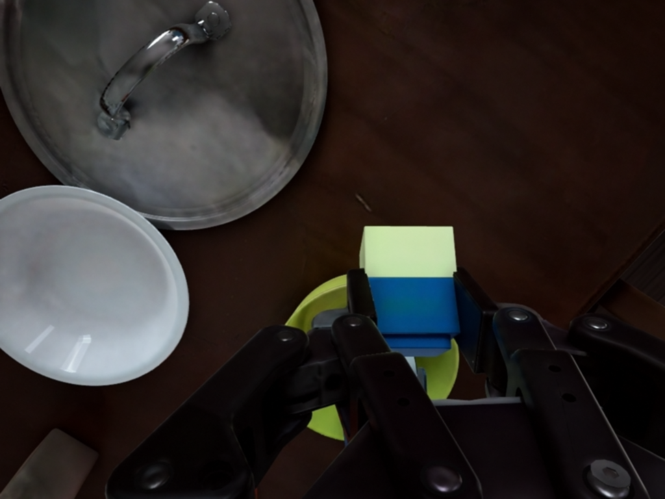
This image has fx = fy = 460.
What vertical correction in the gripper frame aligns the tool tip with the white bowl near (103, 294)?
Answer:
down: 7.0 cm
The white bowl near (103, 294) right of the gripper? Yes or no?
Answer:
no
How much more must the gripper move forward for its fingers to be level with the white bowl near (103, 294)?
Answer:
14.3 cm
